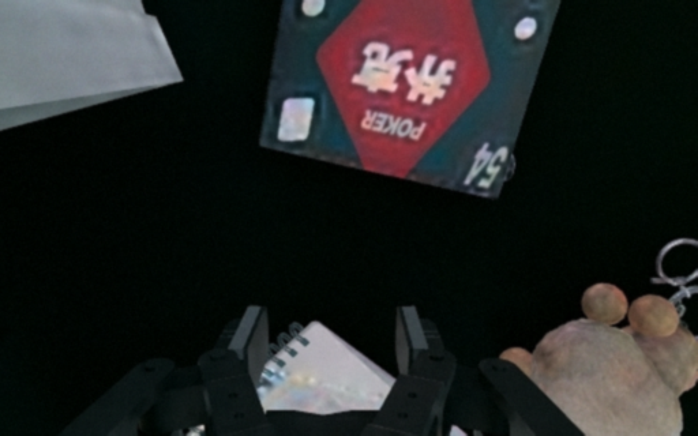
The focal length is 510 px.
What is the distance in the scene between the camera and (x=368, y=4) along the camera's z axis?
0.184 m

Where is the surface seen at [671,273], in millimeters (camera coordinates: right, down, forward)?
(148, 25, 235)

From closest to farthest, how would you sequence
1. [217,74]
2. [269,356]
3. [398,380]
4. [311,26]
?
[398,380] < [311,26] < [217,74] < [269,356]

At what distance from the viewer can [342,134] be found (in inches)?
7.79

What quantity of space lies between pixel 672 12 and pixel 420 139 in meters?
0.112

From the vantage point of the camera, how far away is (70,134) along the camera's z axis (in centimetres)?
21.6

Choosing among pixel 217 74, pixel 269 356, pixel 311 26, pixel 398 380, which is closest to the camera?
pixel 398 380

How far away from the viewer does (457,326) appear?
0.243 m

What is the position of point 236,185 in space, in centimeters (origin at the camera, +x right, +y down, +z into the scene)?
(-4.9, -1.4, 22.3)

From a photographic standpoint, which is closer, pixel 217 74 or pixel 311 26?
pixel 311 26

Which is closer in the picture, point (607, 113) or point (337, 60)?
point (337, 60)

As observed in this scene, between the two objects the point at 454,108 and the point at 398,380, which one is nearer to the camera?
the point at 398,380

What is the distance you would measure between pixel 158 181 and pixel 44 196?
2.01 inches

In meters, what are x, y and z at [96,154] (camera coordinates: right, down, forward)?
(-0.108, -0.027, 0.219)

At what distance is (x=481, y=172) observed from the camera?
202 mm

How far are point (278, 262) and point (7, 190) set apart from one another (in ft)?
0.398

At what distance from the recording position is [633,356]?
0.676 feet

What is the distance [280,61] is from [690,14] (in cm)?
16.2

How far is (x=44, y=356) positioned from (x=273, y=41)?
0.606ft

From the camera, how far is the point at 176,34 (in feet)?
0.671

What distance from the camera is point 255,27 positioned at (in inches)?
8.03

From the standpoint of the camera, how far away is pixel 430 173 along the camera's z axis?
0.203 m
